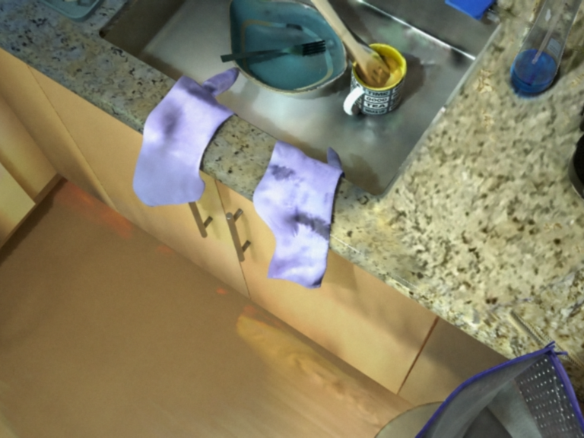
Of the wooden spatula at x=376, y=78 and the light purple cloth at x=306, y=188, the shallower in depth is the light purple cloth.
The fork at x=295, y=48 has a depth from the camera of 50.1 inches.
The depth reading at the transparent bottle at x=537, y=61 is 40.5 inches.
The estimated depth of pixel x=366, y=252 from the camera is 39.5 inches.
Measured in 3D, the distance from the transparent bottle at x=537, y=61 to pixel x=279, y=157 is 14.8 inches.
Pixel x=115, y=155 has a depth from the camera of 56.1 inches.
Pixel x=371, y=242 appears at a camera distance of 39.7 inches.
